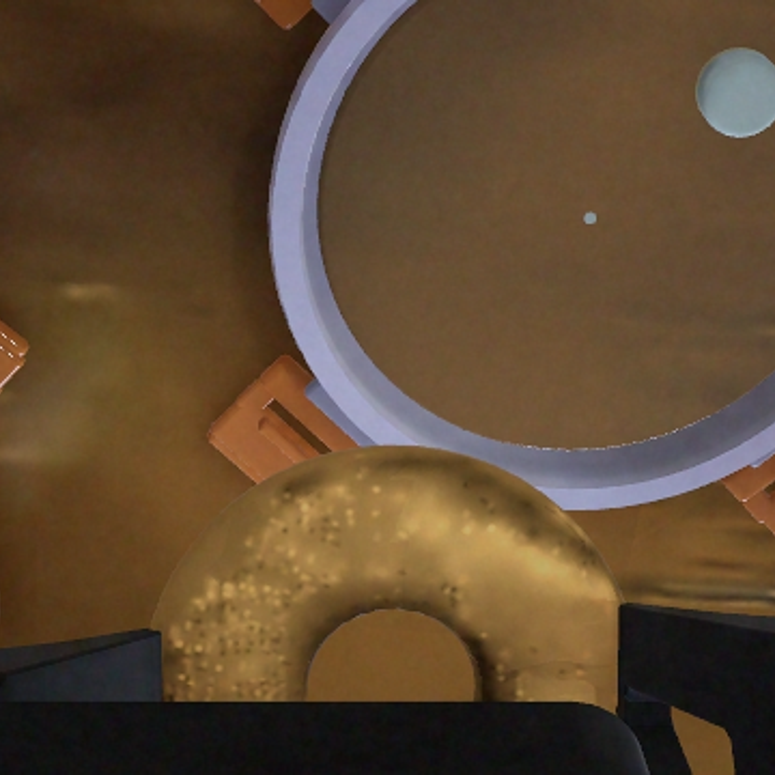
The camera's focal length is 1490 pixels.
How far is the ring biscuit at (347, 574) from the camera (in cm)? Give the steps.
Actual size ≈ 5.5 cm
Opposite edges: (174, 570), (617, 582)
Apparent size = √((617 − 174)² + (582 − 570)²) = 443 px
Depth = focal length × actual size / apparent size = 1490 × 5.5 / 443 = 18.5 cm
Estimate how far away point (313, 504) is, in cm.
18.1
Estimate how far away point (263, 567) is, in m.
0.18
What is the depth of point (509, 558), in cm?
18.3
